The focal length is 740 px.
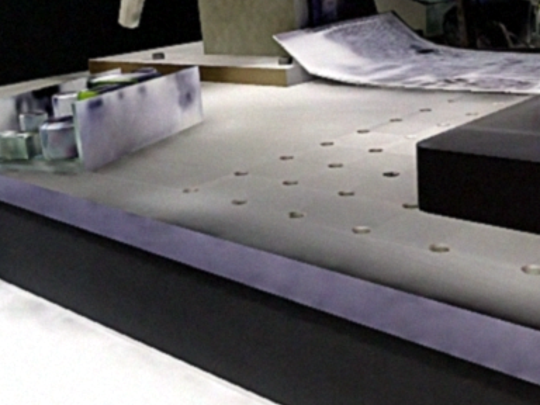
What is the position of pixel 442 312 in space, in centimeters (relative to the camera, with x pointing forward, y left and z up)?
(16.5, -3.8, -2.4)

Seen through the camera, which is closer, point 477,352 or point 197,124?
point 477,352

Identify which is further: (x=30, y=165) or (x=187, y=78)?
(x=187, y=78)

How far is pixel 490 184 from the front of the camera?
0.666ft

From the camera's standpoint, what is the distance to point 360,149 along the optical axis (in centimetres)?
29.9

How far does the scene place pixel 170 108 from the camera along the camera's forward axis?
0.355 meters

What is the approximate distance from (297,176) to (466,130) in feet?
0.214

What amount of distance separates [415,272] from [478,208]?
0.039 m

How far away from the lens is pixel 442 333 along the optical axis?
166mm

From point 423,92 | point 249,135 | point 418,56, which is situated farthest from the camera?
point 418,56

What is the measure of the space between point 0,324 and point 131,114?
132 millimetres

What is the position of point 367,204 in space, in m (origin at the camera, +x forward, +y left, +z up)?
(0.232, -0.031, -0.001)

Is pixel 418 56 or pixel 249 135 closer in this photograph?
pixel 249 135

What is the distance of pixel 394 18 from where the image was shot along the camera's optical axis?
567 millimetres

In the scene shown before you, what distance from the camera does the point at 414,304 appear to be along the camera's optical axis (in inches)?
6.68

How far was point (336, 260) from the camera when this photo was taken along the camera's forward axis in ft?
0.627

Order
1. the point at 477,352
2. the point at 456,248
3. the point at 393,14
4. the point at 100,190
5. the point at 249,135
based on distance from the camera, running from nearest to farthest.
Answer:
the point at 477,352 → the point at 456,248 → the point at 100,190 → the point at 249,135 → the point at 393,14

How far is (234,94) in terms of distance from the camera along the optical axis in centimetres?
45.7

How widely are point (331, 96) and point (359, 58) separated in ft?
0.289

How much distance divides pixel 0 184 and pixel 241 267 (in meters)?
0.148

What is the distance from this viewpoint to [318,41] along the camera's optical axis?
498mm

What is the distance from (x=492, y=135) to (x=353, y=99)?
0.192m

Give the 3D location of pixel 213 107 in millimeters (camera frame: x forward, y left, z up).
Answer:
(420, 33, 55)
